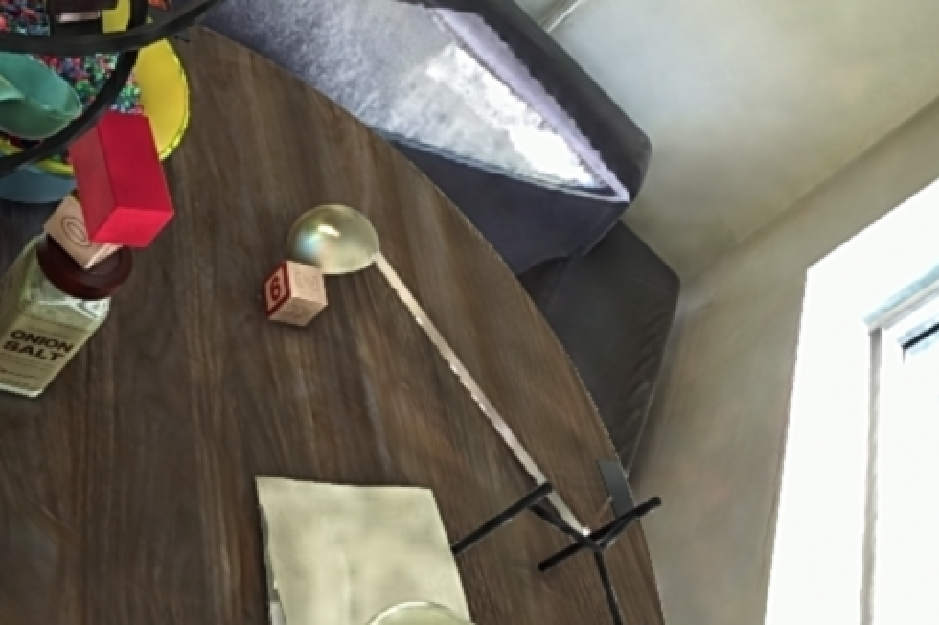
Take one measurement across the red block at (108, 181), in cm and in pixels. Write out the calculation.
Real size ~ 4.0 cm
Edge pixels: (76, 189), (162, 170)
Size in the image = sqrt((162 - 76)**2 + (189 - 170)**2) = 88 px
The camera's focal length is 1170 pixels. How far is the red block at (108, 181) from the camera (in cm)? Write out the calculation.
Depth = focal length * real size / size in the image = 1170 * 4.0 / 88 = 53.2 cm
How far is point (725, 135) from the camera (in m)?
2.197
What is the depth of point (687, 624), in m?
1.400
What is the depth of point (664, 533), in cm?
162.1
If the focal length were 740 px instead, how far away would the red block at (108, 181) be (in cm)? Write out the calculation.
Depth = focal length * real size / size in the image = 740 * 4.0 / 88 = 33.6 cm
